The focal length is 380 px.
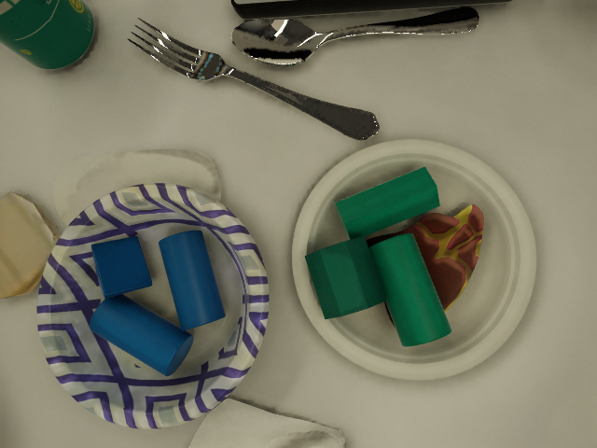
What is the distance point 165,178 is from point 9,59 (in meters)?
0.176

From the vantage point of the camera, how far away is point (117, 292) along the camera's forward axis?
0.243m

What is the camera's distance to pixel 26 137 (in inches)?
11.97

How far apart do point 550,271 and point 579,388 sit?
0.240 ft

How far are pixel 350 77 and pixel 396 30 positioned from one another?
4.6cm

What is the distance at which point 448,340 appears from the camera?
0.243 metres

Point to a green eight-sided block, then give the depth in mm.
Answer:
[341,285], 218 mm

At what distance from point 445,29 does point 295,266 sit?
0.201m

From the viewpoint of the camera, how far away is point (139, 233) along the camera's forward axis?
27.4cm

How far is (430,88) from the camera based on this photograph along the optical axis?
0.273 m

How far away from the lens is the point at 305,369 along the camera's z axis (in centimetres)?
25.7

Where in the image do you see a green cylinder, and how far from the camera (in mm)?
(419, 308), 210 mm

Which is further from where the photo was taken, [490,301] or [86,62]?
[86,62]

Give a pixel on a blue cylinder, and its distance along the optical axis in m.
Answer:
[131, 316], 0.244 m

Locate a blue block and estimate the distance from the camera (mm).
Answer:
(119, 274), 250 mm

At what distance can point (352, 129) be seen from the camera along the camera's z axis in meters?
0.273

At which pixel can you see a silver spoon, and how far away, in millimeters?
(267, 34), 283 millimeters

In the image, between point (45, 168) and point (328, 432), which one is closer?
point (328, 432)

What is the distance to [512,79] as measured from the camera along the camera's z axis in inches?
10.53

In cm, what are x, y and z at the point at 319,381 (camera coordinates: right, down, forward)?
(1.4, 10.5, 25.5)

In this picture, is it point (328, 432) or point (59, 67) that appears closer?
point (328, 432)

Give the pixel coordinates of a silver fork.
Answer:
(336, 119)

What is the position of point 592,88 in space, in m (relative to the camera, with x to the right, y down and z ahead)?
(0.200, -0.092, 0.261)
